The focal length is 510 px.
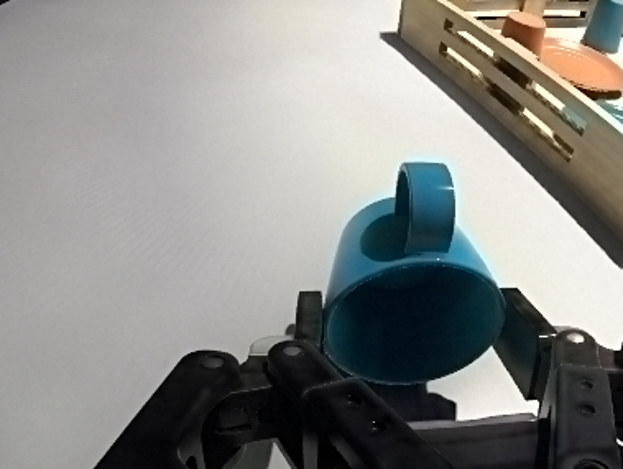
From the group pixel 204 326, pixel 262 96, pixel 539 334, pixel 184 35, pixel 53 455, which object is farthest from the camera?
pixel 184 35

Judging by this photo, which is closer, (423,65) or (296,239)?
(296,239)

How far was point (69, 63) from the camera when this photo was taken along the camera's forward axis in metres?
0.374

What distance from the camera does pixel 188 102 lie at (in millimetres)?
328

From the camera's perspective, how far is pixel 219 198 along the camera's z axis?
26.2cm

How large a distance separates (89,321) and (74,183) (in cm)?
9.9

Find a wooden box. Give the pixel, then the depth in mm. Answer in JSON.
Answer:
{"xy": [431, 9], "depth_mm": 364}

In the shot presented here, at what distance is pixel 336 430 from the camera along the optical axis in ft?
0.282

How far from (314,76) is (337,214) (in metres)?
0.146

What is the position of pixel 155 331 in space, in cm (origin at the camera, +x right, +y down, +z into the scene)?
(-6.4, 4.0, 20.3)

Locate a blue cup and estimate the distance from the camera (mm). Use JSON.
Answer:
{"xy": [433, 306], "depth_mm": 189}

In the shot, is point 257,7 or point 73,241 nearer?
point 73,241

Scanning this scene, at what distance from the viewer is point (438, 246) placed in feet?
0.455

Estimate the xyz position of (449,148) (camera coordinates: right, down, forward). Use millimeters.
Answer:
(84, -51, 301)

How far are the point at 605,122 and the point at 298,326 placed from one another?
0.209 m

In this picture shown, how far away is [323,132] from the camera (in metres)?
0.307

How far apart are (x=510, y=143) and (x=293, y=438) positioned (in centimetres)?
25.4

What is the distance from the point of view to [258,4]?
46.6 cm

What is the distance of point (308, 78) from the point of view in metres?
0.357
